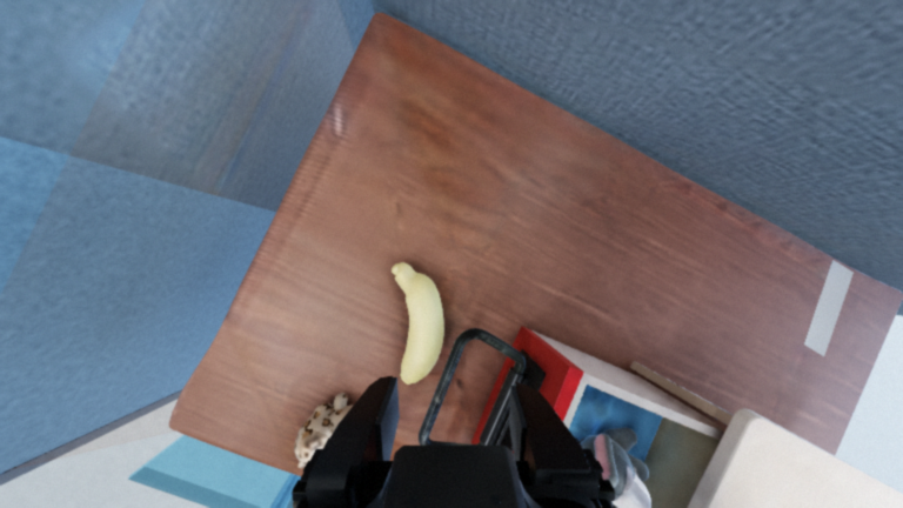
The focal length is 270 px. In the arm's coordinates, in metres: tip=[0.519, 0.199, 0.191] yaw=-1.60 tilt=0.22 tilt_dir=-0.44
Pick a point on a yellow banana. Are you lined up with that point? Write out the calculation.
Yellow banana: at (415, 368)
Going straight down, the gripper lands at: (442, 334)
Offset right in the picture: about -0.021 m
Offset up in the picture: about -0.024 m
Picture right, in the arm's axes = (cos(yaw), sin(yaw)) = (cos(-1.60), sin(-1.60)) = (-0.029, -1.000)
Picture up, in the arm's axes = (-sin(yaw), cos(yaw)) = (1.000, -0.029)
Move = offset right * picture right + offset up * picture up = -0.021 * (-0.029, -1.000) + (-0.024) * (1.000, -0.029) = (-0.023, 0.022) m
New position = tip + move = (0.519, 0.199) + (-0.023, 0.022) = (0.496, 0.221) m
Length of the move = sqrt((-0.023)^2 + 0.022^2) = 0.032 m
Lined up (within 0.02 m)? 0.032 >= 0.02, so no
